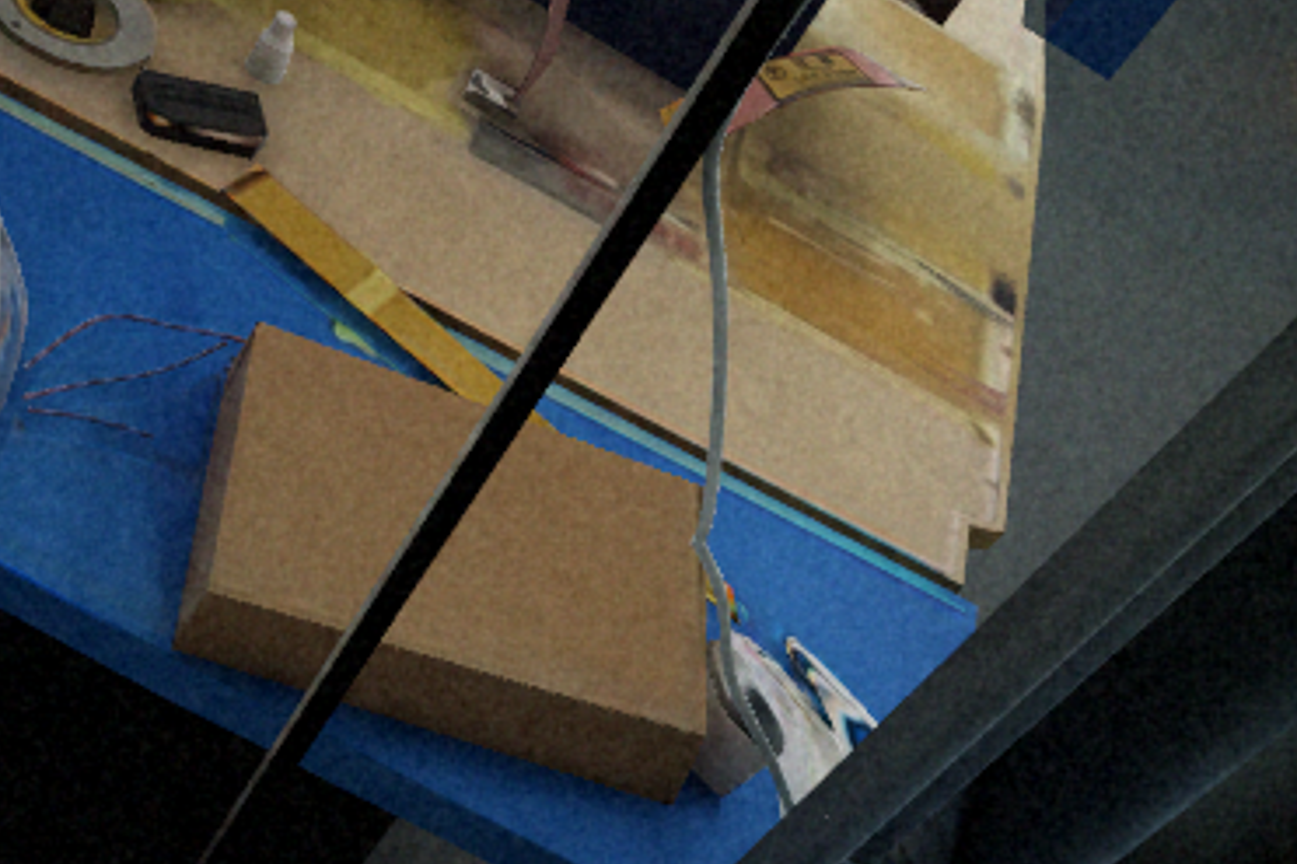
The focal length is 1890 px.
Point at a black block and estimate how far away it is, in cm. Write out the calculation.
Position in the image: (211, 113)
Edges: (133, 99), (268, 129)
Span in the image = √((268 - 133)² + (129 - 99)²) = 138 px
True span ≈ 10.6 cm
Depth = focal length · true span / span in the image = 1890 · 10.6 / 138 = 145.2 cm
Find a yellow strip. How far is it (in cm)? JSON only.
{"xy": [344, 274], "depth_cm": 152.7}
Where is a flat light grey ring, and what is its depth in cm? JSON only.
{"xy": [127, 15], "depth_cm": 155.2}
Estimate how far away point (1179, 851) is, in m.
1.45
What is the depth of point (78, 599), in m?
1.24
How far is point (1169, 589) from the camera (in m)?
1.16
